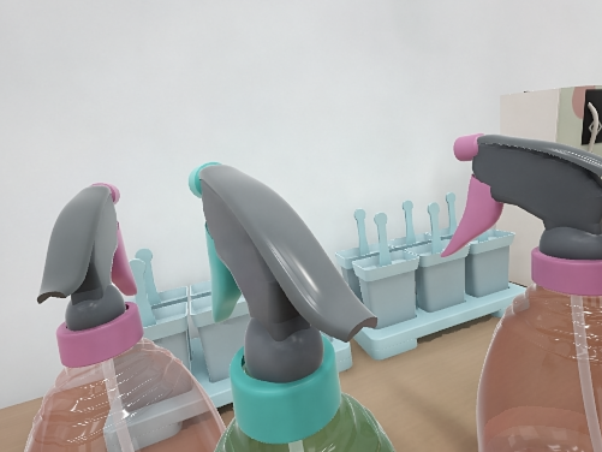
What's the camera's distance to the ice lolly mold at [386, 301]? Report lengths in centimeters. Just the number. 31.5
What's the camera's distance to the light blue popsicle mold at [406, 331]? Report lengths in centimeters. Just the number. 30.8
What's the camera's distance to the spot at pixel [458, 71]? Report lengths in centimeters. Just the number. 44.7
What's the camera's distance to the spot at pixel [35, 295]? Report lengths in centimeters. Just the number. 32.7
